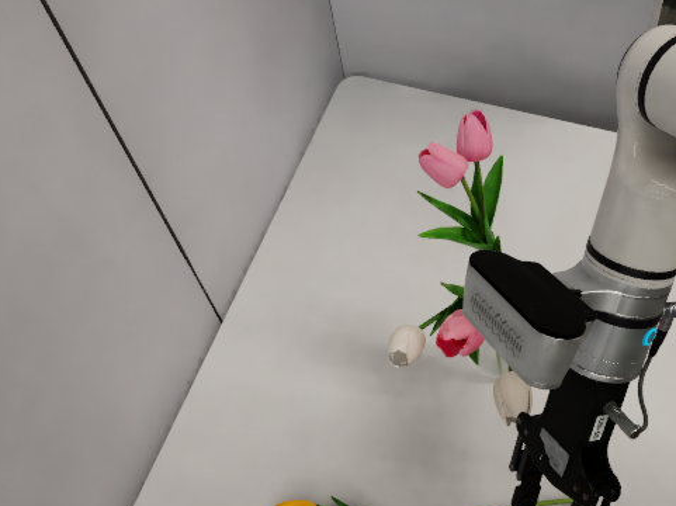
What's the depth of the pink tulip at [471, 148] in this frame?
Answer:
~33.1 inches
What's the depth of point [634, 37] in this frame?
Answer:
~44.5 inches
What's the depth of point [612, 103] in this frame?
Answer:
~49.0 inches
What's the depth of point [160, 162] in this frame?
Answer:
~35.7 inches
What's the depth of point [231, 14] in this frame?
Answer:
~37.6 inches
What's the depth of point [409, 190] in this frame?
Answer:
~46.3 inches
